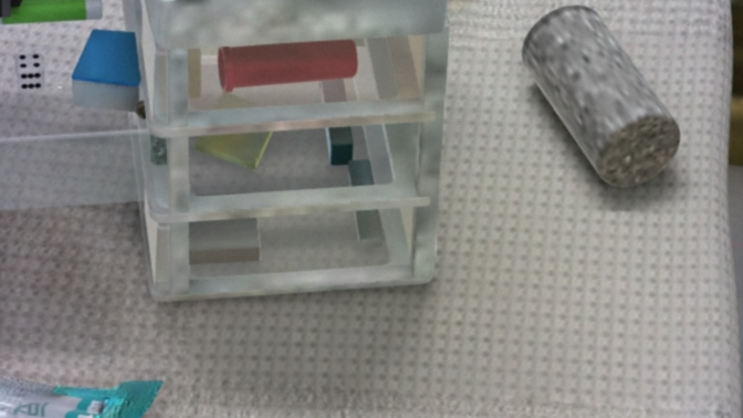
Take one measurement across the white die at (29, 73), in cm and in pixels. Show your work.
True span ≈ 2.1 cm
Endpoints: (28, 53), (31, 90)
Span in the image = √((31 − 28)² + (90 − 53)²) = 37 px
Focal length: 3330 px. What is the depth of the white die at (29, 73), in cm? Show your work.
Distance = focal length × true span ÷ span in the image = 3330 × 2.1 ÷ 37 = 189.0 cm
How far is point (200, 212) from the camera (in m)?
1.807
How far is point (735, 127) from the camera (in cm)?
302.8
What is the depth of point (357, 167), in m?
1.916
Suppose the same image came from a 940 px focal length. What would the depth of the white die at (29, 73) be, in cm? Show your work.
Distance = focal length × true span ÷ span in the image = 940 × 2.1 ÷ 37 = 53.4 cm
